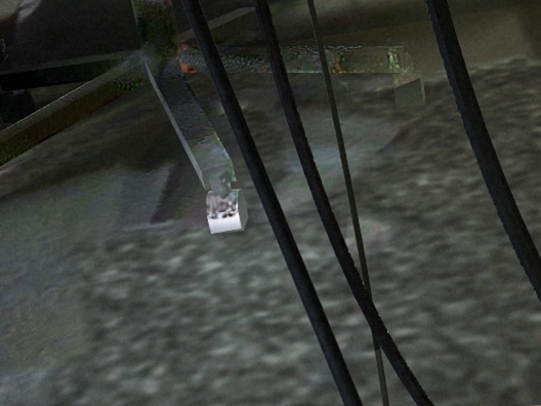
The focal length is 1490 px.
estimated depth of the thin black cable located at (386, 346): 704 mm.
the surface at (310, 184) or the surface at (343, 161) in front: The surface at (310, 184).
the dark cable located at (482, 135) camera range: 698 mm.
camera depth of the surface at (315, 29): 1031 mm.
